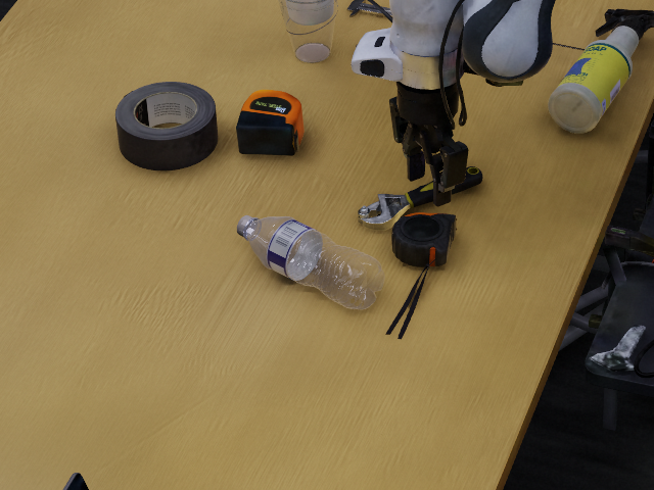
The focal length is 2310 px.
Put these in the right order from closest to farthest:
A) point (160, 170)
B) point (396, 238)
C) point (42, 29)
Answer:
point (396, 238) → point (160, 170) → point (42, 29)

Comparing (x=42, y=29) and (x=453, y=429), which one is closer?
(x=453, y=429)

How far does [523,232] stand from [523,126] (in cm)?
21.6

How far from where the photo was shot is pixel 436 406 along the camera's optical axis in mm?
2562

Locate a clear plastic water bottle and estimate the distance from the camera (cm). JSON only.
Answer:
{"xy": [313, 264], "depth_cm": 268.4}

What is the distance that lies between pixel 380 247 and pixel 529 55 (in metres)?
0.34

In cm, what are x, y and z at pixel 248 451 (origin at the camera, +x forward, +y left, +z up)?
(251.9, 8.5, -22.5)

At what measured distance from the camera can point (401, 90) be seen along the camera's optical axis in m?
2.72

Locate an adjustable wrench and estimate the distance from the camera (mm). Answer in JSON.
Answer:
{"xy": [392, 201], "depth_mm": 2827}

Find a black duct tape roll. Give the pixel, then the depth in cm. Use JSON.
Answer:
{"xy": [184, 140], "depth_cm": 289.3}

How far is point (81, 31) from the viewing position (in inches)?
124.83

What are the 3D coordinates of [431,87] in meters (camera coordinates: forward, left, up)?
(2.689, -0.122, 0.184)

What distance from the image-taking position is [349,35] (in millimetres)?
3136

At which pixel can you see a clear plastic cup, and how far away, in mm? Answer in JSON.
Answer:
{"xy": [302, 21], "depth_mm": 3030}

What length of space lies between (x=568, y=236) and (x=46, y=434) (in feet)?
2.23

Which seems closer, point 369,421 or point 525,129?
point 369,421

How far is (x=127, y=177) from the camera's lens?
2910 mm

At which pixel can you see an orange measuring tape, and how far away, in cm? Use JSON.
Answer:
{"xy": [276, 116], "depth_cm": 291.4}

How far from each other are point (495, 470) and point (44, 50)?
1003 millimetres

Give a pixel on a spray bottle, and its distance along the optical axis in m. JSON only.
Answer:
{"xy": [596, 92], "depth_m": 2.909}

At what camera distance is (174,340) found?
2666 millimetres

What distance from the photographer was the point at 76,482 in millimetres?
2191

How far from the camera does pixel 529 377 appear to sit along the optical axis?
2.59 meters
